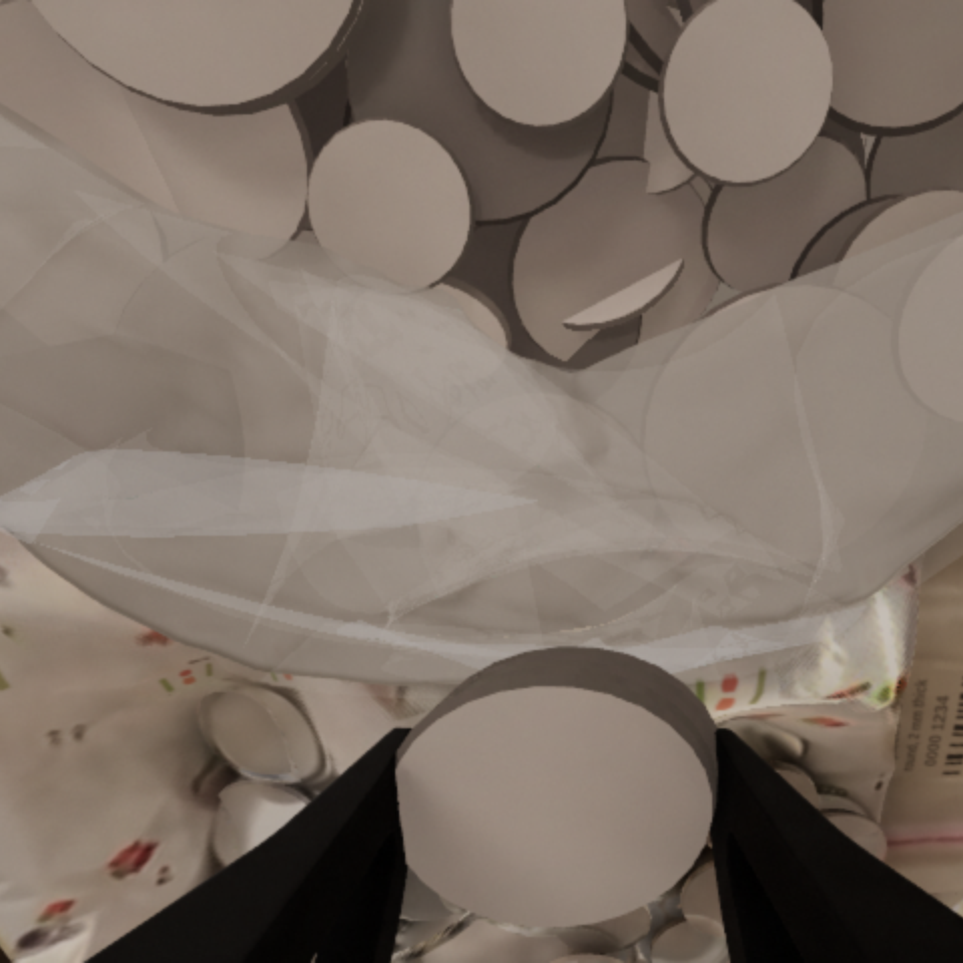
lateral and vertical end effector move to the small off-white disc located at (739,79)	right: 30 mm and up: 102 mm
gripper advance to level with the small off-white disc located at (739,79)	49 mm
